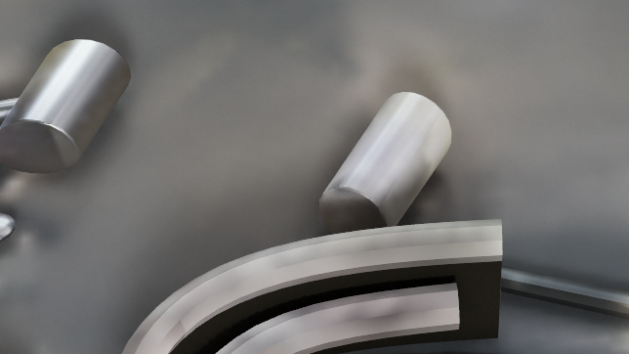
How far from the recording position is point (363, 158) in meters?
0.60

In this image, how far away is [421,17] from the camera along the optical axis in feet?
2.15

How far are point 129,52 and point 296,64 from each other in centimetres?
4.4

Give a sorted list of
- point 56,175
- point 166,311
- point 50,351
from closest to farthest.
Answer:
1. point 166,311
2. point 50,351
3. point 56,175

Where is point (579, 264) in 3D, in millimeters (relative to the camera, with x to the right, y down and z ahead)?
(60, 20, 591)

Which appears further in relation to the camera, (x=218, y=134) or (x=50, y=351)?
(x=218, y=134)

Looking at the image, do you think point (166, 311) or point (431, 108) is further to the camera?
point (431, 108)

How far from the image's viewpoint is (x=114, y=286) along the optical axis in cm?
60.1

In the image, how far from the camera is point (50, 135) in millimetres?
617

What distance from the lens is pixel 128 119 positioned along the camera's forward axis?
2.102ft

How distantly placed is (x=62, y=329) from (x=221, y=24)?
0.11 metres

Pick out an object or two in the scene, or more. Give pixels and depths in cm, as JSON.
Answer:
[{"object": "small metal cylinder", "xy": [58, 99], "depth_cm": 62.0}, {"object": "thin rod", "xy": [585, 294], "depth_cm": 57.6}, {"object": "curved metal shoe", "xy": [345, 294], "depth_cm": 56.6}, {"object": "short silver cylinder", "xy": [397, 168], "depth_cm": 59.5}]

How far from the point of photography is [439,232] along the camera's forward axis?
1.831 feet

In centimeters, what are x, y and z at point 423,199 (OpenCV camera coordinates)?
(2.5, 0.5, 61.1)

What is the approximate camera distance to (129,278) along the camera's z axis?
0.60 meters

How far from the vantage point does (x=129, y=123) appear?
2.099 ft

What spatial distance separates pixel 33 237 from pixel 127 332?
41 mm
